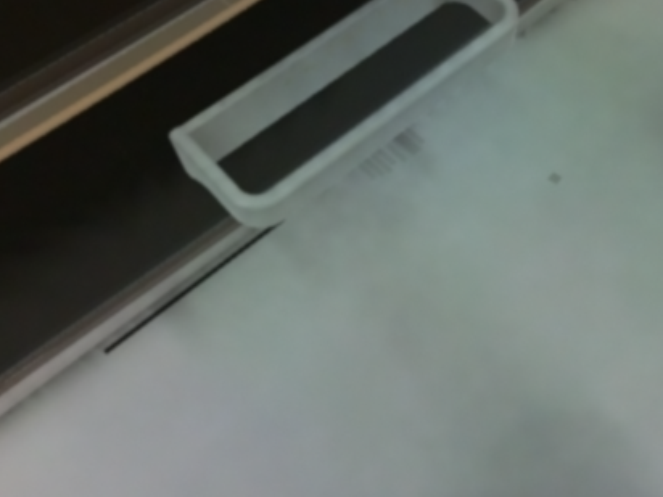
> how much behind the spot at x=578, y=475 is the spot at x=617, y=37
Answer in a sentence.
The spot at x=617, y=37 is farther by 7 cm.
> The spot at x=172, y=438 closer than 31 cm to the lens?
Yes.
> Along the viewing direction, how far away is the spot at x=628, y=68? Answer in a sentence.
Its depth is about 28 cm.
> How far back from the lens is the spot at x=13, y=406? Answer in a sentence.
That's 25 cm.
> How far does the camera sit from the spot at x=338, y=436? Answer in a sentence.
I'd estimate 23 cm.
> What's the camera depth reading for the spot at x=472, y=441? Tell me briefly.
Approximately 22 cm.
